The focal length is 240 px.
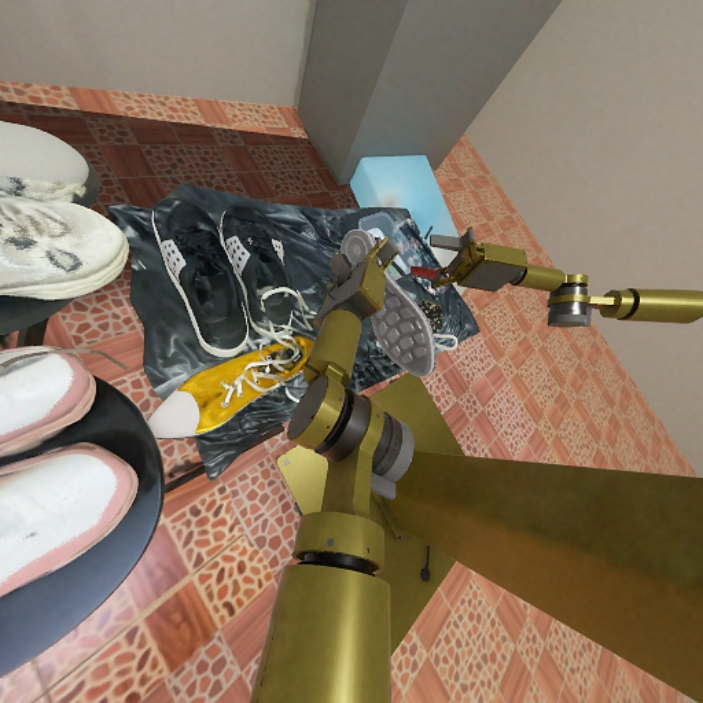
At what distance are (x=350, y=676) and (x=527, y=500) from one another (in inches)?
13.26

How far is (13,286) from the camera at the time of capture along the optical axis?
308 millimetres

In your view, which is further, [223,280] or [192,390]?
[223,280]

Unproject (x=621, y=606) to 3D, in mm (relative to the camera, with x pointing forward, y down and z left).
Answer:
(230, 244, -258)

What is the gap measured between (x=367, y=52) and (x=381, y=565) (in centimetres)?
147.3

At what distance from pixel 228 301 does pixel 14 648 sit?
476 millimetres

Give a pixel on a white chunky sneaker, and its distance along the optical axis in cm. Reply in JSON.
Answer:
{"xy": [45, 265], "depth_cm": 31.2}

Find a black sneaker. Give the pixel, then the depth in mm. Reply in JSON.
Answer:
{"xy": [197, 242], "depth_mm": 425}

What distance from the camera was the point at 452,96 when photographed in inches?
47.22

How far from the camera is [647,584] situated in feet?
0.673

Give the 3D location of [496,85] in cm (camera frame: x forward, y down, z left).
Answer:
(129.9, -143.6, -78.3)

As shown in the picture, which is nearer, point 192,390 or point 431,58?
point 192,390

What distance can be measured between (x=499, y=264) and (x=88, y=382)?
0.667m

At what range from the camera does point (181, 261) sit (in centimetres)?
39.1

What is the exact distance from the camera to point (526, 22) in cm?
105.4

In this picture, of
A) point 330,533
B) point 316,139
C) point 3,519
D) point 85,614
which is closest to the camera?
point 330,533

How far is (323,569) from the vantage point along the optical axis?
12.6cm

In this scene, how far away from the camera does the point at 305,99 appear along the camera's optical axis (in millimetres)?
1223

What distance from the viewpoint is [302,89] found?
3.983 ft
